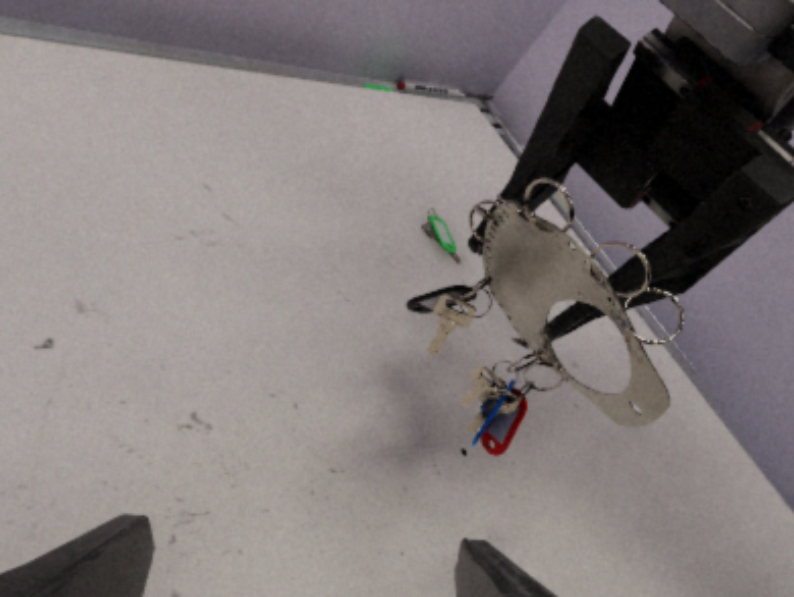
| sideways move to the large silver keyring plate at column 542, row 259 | right by 9.3 centimetres |
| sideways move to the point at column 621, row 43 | right by 12.0 centimetres |
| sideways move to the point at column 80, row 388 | left by 14.0 centimetres |
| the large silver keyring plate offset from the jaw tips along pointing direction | 17.7 centimetres |
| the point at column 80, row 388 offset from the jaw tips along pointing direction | 18.8 centimetres |
